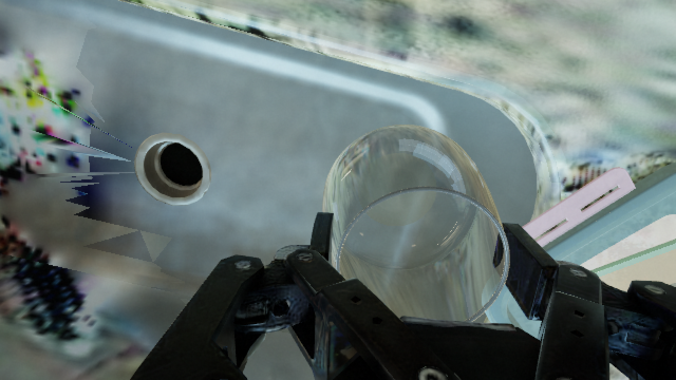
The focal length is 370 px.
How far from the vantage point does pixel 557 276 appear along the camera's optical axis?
0.112m

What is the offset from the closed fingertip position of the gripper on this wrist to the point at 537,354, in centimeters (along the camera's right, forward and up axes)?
(1.2, -8.4, -1.9)

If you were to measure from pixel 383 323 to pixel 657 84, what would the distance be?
0.802 ft

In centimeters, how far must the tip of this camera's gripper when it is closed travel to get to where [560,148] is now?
13.3

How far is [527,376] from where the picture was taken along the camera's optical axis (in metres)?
0.078

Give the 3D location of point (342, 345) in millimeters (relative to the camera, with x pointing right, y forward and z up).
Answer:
(1, 96, -41)

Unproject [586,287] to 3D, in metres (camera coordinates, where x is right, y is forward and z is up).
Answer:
(0.072, 0.106, -0.028)

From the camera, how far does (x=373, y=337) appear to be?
0.077 metres

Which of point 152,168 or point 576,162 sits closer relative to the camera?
point 576,162

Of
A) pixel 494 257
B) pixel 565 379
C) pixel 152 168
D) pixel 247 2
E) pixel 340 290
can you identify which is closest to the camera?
pixel 565 379

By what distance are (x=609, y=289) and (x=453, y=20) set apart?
0.528 feet

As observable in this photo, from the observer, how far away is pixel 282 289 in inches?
4.30

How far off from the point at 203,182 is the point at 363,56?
1.175 ft

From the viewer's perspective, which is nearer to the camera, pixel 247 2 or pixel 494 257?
pixel 494 257

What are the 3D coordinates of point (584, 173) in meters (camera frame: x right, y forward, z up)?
(0.160, 0.237, 0.011)

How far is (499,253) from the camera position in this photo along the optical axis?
156mm

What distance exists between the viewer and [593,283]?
0.108 meters

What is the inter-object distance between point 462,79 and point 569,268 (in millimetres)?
140

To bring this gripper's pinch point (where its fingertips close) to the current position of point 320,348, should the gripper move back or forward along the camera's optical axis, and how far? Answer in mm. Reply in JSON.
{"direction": "back", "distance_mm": 70}

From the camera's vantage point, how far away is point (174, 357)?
75 millimetres

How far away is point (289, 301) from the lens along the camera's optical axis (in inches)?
4.38

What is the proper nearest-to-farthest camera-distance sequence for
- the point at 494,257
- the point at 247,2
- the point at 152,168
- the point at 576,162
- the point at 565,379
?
the point at 565,379, the point at 494,257, the point at 247,2, the point at 576,162, the point at 152,168

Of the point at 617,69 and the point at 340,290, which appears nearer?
the point at 340,290

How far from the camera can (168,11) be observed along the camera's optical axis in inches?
8.55

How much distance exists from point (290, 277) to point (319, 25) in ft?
0.521

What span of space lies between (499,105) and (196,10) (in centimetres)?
19.2

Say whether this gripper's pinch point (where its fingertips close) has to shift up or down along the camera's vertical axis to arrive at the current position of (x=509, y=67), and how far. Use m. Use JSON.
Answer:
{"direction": "up", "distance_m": 0.092}
